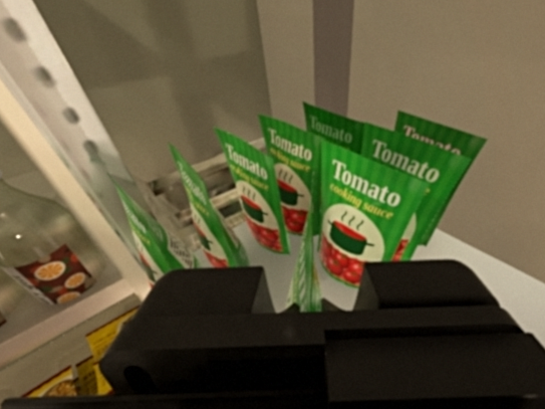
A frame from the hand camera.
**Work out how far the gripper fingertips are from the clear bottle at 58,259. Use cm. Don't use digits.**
twenty-nine centimetres

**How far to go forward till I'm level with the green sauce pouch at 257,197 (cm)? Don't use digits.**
sixteen centimetres

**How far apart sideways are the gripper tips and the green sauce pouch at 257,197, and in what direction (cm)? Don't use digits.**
left by six centimetres

